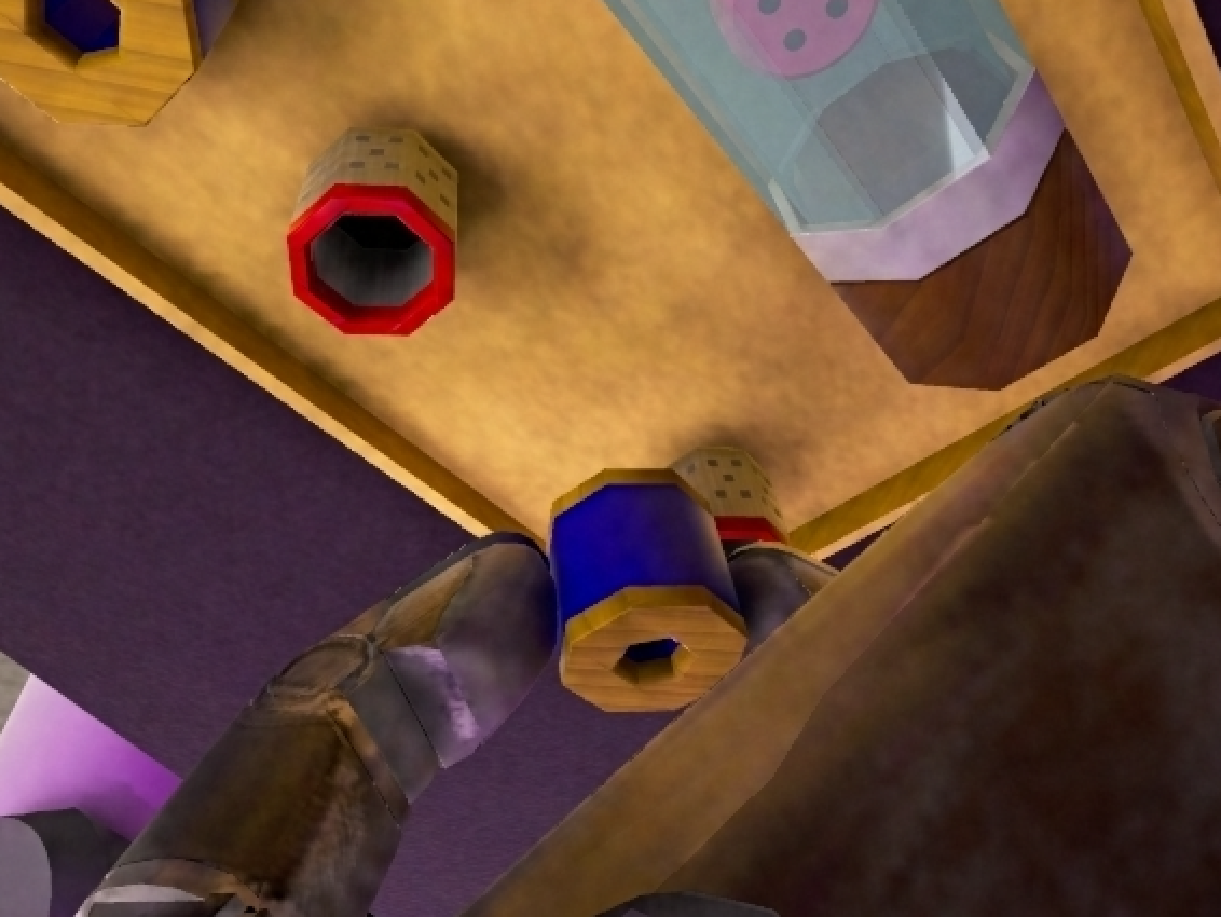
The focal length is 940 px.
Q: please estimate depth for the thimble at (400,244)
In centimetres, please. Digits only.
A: 12.6
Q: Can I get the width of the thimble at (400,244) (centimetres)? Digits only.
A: 1.9
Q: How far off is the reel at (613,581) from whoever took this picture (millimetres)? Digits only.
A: 107
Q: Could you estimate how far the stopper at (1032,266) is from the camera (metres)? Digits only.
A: 0.105
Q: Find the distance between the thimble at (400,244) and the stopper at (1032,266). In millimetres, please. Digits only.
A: 77
